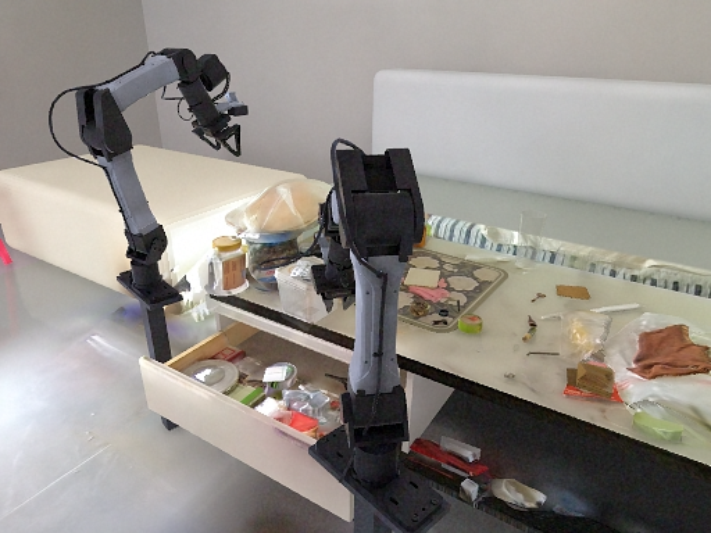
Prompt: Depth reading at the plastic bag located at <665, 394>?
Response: approx. 0.819 meters

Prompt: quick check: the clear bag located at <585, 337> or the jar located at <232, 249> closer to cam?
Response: the clear bag

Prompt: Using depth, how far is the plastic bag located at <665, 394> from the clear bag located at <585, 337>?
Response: approx. 0.207 meters

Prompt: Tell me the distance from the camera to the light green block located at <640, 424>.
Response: approx. 0.811 meters

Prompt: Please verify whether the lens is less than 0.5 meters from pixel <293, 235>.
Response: no

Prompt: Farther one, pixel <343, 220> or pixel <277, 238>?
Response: pixel <277, 238>

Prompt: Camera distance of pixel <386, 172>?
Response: approx. 0.628 meters

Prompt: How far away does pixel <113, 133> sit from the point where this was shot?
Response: approx. 1.046 meters

